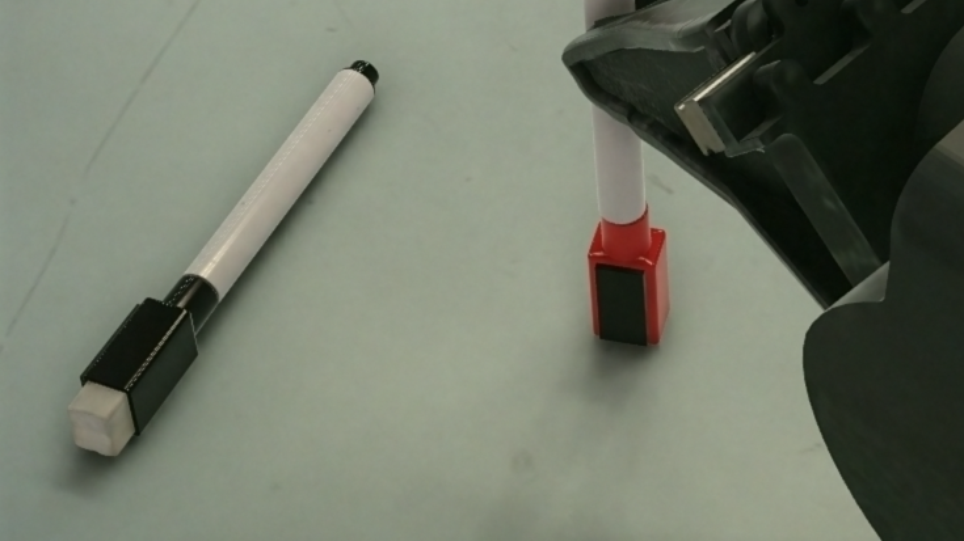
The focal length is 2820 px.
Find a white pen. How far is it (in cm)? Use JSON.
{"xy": [308, 132], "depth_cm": 59.3}
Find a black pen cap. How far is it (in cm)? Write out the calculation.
Position in the image: (130, 376)
Opposite edges: (80, 446), (201, 279)
Apparent span = sqrt((201 - 80)^2 + (446 - 279)^2) = 206 px
Actual span: about 4.2 cm
Distance from the camera = focal length * actual span / apparent span = 2820 * 4.2 / 206 = 57.5 cm
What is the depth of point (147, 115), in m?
0.613
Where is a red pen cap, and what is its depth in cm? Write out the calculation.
Position in the image: (642, 256)
Opposite edges: (589, 276), (667, 272)
Apparent span = sqrt((667 - 589)^2 + (276 - 272)^2) = 78 px
Actual span: about 1.6 cm
Distance from the camera = focal length * actual span / apparent span = 2820 * 1.6 / 78 = 57.8 cm
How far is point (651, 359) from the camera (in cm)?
55.8
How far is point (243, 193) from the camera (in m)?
0.595
